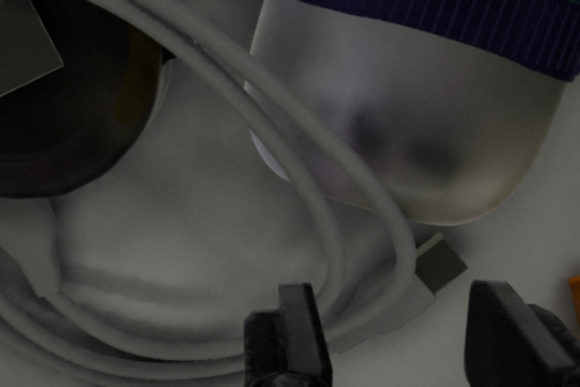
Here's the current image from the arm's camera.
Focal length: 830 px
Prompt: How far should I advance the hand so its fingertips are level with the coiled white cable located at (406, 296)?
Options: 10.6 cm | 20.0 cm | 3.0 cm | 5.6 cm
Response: 5.6 cm

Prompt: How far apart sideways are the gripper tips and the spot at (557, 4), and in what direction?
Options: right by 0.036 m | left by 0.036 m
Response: right by 0.036 m

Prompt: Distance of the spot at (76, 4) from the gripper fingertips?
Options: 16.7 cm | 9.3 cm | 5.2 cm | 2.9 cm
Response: 9.3 cm

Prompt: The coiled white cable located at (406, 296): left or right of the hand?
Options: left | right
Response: right

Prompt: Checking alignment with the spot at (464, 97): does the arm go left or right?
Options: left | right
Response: right

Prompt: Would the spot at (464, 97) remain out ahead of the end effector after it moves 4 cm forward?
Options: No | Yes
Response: No

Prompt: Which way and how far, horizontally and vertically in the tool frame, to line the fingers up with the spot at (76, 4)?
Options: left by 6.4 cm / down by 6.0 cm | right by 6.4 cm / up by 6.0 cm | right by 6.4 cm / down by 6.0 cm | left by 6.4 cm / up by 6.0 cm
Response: left by 6.4 cm / up by 6.0 cm

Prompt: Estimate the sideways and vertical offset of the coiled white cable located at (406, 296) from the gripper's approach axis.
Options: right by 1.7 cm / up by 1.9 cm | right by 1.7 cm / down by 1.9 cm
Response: right by 1.7 cm / down by 1.9 cm

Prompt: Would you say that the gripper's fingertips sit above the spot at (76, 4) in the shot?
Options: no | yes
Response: no

